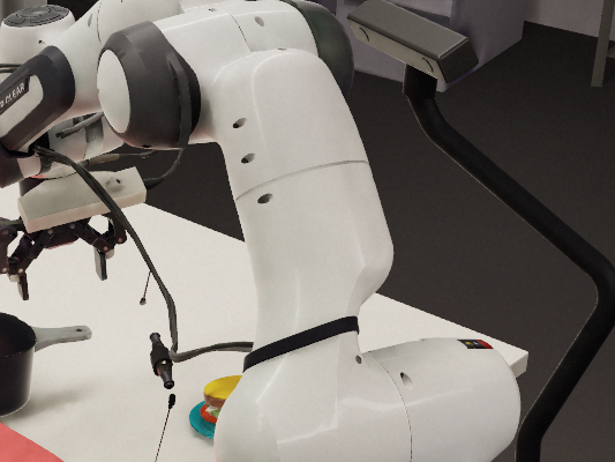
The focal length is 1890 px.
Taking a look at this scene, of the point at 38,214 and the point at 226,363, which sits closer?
the point at 38,214

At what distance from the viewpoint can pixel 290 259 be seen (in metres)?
1.431

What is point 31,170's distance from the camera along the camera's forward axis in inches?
74.42

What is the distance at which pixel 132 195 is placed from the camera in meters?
2.003

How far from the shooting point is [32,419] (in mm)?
2134

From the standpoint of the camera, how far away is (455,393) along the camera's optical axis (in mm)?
1438

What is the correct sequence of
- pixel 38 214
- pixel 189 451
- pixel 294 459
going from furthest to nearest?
pixel 189 451, pixel 38 214, pixel 294 459

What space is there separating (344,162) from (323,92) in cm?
5.8

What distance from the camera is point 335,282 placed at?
4.659 feet

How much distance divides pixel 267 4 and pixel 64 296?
0.918 metres

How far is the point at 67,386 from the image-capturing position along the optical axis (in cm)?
220.9

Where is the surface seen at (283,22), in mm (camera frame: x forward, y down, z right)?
(1561, -172, -20)

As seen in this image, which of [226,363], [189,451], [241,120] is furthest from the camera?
[226,363]

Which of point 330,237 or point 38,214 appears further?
point 38,214

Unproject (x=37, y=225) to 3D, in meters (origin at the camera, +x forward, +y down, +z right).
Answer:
(1.975, -0.005, -0.282)

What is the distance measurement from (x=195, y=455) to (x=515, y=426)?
0.684 metres

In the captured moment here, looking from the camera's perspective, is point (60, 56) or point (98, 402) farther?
point (98, 402)

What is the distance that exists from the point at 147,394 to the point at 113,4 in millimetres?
680

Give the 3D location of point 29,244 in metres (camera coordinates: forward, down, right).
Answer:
(2.103, 0.015, -0.309)

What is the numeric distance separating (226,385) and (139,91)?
700 millimetres

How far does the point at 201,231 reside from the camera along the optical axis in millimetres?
2631

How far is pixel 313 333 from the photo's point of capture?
4.605ft

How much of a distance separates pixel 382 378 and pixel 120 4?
17.06 inches
